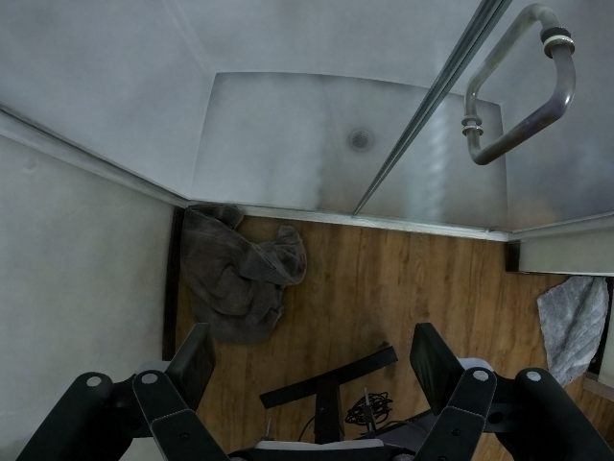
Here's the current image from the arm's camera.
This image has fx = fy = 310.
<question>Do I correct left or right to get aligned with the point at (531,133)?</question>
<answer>right</answer>
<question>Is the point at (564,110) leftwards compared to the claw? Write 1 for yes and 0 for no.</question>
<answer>0</answer>
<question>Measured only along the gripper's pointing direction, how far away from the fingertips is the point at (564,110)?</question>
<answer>7.5 cm</answer>
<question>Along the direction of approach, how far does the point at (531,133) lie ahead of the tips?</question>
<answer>12.3 cm</answer>
